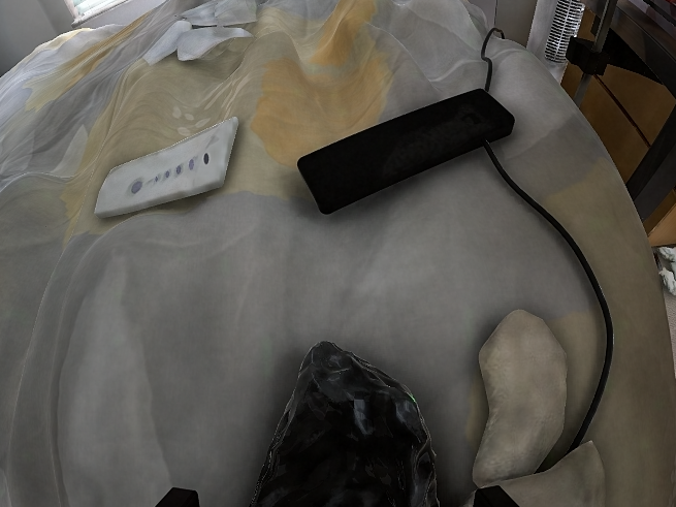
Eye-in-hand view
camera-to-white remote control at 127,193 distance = 230 millimetres
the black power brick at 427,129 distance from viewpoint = 229 millimetres
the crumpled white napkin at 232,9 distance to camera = 421 millimetres
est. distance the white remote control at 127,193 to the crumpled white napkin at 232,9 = 374 millimetres
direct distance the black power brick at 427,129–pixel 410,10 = 233 millimetres
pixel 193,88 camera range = 362 millimetres
